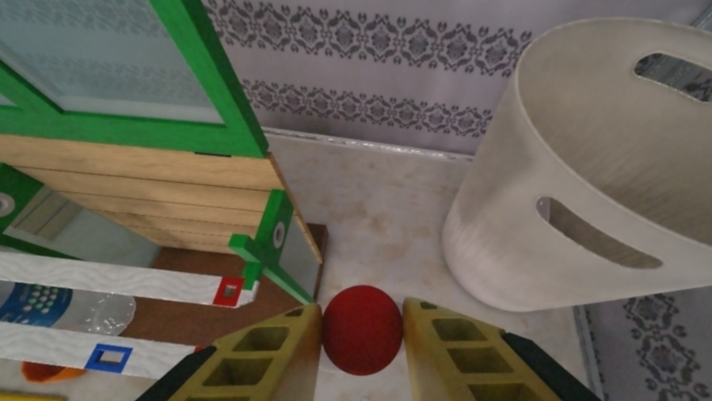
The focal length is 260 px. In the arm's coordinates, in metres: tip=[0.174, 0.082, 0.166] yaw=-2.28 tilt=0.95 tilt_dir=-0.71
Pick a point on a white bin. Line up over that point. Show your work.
White bin: pixel (690, 163)
Spot straight below the gripper: (365, 338)
Offset right in the picture ≈ 0.372 m
Offset up in the picture ≈ 0.170 m
Picture right, in the arm's axes = (cos(yaw), sin(yaw)) = (cos(-2.28), sin(-2.28)) = (-0.651, -0.759)
Picture up, in the arm's axes = (-sin(yaw), cos(yaw)) = (0.759, -0.651)
Move = offset right × picture right + offset up × picture up = 0.372 × (-0.651, -0.759) + 0.170 × (0.759, -0.651) = (-0.113, -0.393) m
New position = tip + move = (0.174, 0.082) + (-0.113, -0.393) = (0.061, -0.311) m
Length of the move = √((-0.113)² + (-0.393)²) = 0.409 m
Lined up before moving (within 0.02 m)? 0.409 ≥ 0.02, so no
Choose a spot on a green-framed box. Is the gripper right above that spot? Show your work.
Green-framed box: pixel (191, 288)
Spot straight below the gripper: (365, 338)
Offset right in the picture ≈ -0.129 m
Offset up in the picture ≈ 0.030 m
Picture right, in the arm's axes = (cos(yaw), sin(yaw)) = (cos(-2.28), sin(-2.28)) = (-0.651, -0.759)
Picture up, in the arm's axes = (-sin(yaw), cos(yaw)) = (0.759, -0.651)
Move = offset right × picture right + offset up × picture up = -0.129 × (-0.651, -0.759) + 0.030 × (0.759, -0.651) = (0.107, 0.078) m
New position = tip + move = (0.174, 0.082) + (0.107, 0.078) = (0.281, 0.160) m
Length of the move = √(0.107² + 0.078²) = 0.132 m
Lined up (within 0.02 m)? 0.132 ≥ 0.02, so no
